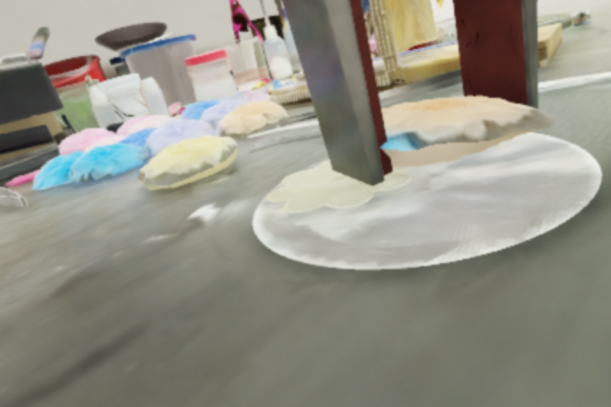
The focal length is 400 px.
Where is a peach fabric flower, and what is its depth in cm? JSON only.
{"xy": [424, 121], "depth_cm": 9.6}
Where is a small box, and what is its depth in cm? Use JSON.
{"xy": [26, 135], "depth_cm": 36.5}
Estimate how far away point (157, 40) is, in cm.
52.0
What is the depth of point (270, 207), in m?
0.128
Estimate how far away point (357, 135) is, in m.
0.093
